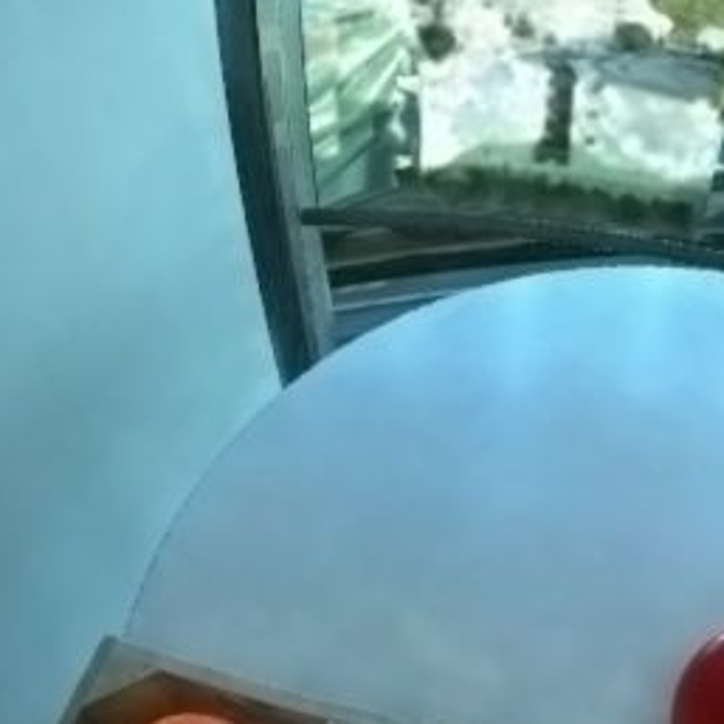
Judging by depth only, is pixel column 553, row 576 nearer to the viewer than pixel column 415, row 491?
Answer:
yes
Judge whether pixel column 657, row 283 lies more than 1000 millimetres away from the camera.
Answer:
no
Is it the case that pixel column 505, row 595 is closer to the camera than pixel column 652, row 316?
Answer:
yes
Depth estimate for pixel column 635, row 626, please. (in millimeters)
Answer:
300 millimetres, roughly.
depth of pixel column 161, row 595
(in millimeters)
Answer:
It's 368 millimetres away.
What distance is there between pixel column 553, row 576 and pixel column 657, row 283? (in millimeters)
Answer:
I get 402 millimetres.
